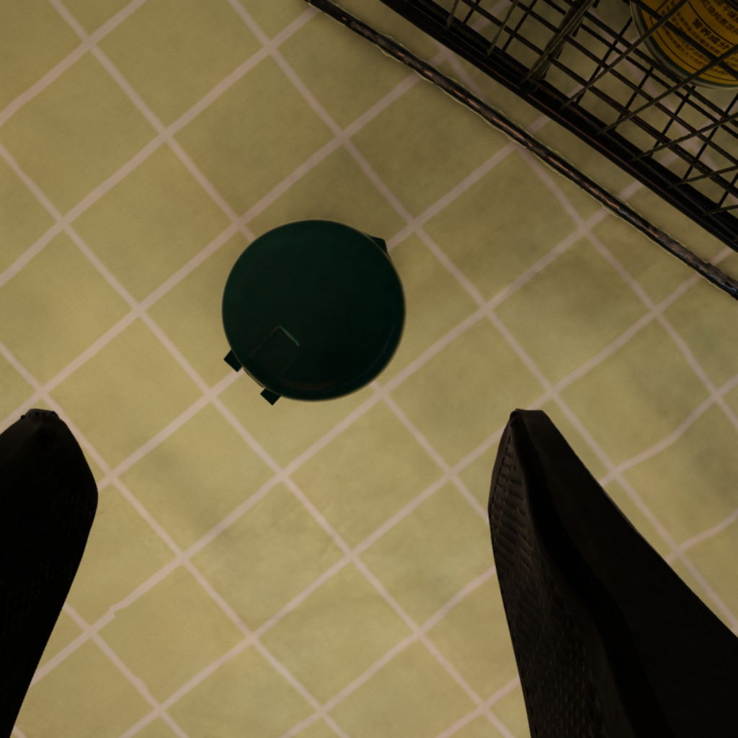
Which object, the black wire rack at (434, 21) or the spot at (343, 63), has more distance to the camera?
spot at (343, 63)
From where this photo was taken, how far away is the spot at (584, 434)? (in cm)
22.1
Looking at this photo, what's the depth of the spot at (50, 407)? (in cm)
21.6
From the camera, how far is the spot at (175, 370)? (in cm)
21.5
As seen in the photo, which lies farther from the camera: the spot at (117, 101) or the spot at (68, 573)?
spot at (117, 101)
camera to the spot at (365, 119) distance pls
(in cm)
20.9
